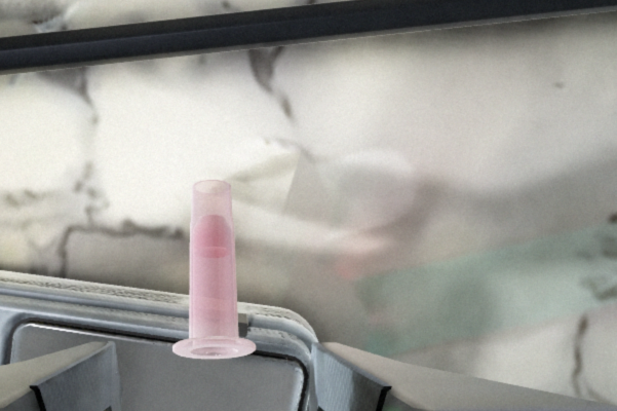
to reach the black pencil near [475, 5] do the jaws go right? Return a boolean.

True

Which one, up or down in the camera frame, makes the tool point straight at the small pink tube near [214, 219]?

up

In a straight line, how far is the surface at [269, 359] from the fingertips (millimeters)? Leave out the unit.

14

How much do I need to move up or down, in my own frame, to center the gripper on the black pencil near [475, 5] (millimeters)?

up: 64

How far must the jaws travel forward to reach the level of the small pink tube near [214, 219] (millimeters)? Leave out the unit.

15

